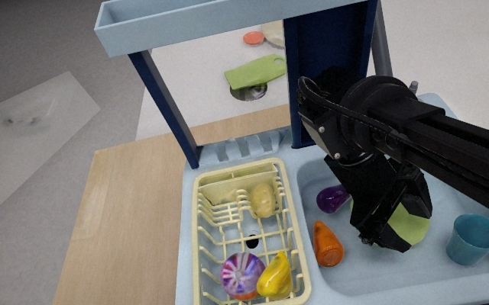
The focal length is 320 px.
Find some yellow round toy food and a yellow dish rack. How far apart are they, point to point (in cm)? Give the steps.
Yellow round toy food: at (258, 196), depth: about 35.7 cm
Yellow dish rack: at (219, 187), depth: about 37.6 cm
Gap across the image: about 4.6 cm
Depth gap = 37.6 - 35.7 = 1.9 cm
Straight-line distance = sqrt(gap across the image^2 + depth gap^2) = sqrt(4.6^2 + 1.9^2) = 5.0 cm
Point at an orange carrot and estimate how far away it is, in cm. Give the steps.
Position in the image: (325, 240)
Opposite edges: (326, 225), (330, 266)
Span in the image = sqrt((330 - 326)^2 + (266 - 225)^2) = 41 px
Physical span: about 4.4 cm
Depth = focal length * physical span / span in the image = 320 * 4.4 / 41 = 34.3 cm
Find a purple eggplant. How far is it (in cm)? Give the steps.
Position in the image: (333, 196)
Opposite edges: (324, 189), (339, 208)
Span in the image = sqrt((339 - 324)^2 + (208 - 189)^2) = 24 px
Physical span: about 2.7 cm
Depth = focal length * physical span / span in the image = 320 * 2.7 / 24 = 36.0 cm
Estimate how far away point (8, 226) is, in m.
1.45
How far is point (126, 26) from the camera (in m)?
0.23
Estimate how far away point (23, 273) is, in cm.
129.6
